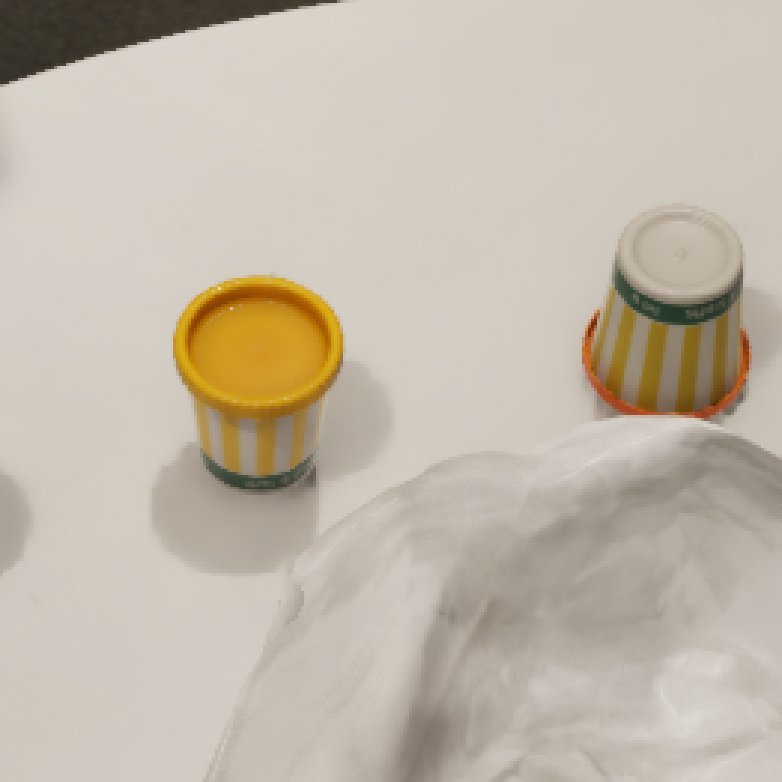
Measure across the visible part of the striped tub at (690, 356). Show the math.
Actual size ≈ 4.2 cm
Edge pixels: (603, 304), (742, 312)
Apparent size = √((742 − 603)² + (312 − 304)²) = 139 px
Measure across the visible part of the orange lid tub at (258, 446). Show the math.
Actual size ≈ 3.7 cm
Edge pixels: (197, 443), (318, 443)
Apparent size = 318 − 197 = 121 px
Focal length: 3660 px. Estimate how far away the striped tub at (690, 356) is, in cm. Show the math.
Depth = focal length × actual size / apparent size = 3660 × 4.2 / 139 = 110.6 cm
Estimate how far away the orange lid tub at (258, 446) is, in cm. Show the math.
Depth = focal length × actual size / apparent size = 3660 × 3.7 / 121 = 111.9 cm
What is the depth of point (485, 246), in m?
1.187
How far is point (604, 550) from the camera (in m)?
1.049
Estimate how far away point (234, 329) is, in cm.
111.2
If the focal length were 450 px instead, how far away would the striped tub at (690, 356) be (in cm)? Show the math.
Depth = focal length × actual size / apparent size = 450 × 4.2 / 139 = 13.6 cm
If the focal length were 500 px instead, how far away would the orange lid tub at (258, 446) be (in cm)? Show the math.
Depth = focal length × actual size / apparent size = 500 × 3.7 / 121 = 15.3 cm
